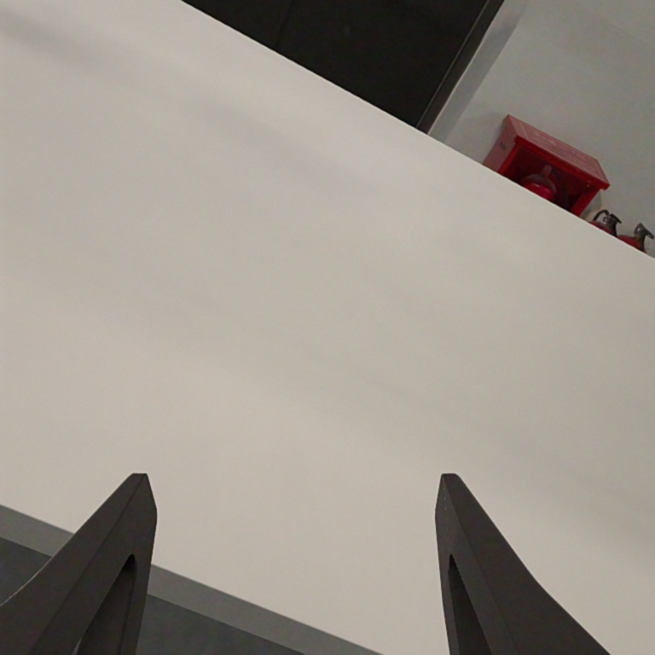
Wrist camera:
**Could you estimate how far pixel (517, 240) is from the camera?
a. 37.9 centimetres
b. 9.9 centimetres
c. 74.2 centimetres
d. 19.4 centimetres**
c

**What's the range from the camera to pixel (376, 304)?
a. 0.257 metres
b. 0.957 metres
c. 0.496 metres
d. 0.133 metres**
c

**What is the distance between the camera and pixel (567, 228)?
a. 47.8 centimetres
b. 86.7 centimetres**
b

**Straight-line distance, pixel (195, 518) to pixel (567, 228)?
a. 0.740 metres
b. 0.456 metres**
a

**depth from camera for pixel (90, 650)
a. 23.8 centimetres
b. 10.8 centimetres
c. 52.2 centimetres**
b

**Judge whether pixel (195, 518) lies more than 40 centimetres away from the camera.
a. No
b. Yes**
a

